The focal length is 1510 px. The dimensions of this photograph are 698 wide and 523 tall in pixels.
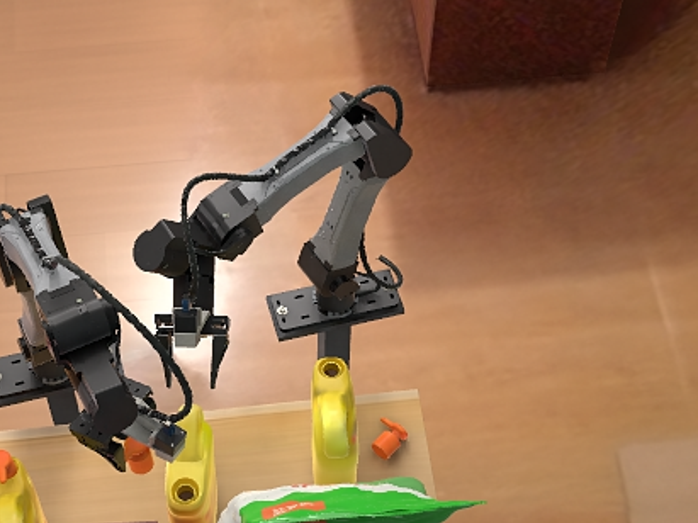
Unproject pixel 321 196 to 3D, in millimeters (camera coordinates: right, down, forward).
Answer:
(-62, -149, 3453)

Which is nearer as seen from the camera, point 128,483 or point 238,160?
point 128,483

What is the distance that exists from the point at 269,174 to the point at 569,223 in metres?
1.498

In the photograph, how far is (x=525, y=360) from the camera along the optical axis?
126.50 inches

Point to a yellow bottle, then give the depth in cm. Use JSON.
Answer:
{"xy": [335, 454], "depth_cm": 208.3}

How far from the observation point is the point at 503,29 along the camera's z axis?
138.31 inches

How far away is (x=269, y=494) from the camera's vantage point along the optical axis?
1.871m

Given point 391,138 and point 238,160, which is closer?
point 391,138

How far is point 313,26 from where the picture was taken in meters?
3.756

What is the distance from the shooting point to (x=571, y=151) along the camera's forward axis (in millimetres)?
3545

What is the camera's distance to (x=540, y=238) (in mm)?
3399

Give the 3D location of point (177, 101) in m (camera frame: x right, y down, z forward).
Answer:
(-0.409, -0.382, 3.607)

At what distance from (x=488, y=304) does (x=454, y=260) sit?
136 mm

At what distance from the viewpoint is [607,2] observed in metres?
3.483

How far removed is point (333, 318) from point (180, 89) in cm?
137.1

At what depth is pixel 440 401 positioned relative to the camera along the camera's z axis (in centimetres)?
315.1

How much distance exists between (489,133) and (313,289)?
1.243m

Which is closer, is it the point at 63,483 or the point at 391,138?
the point at 391,138
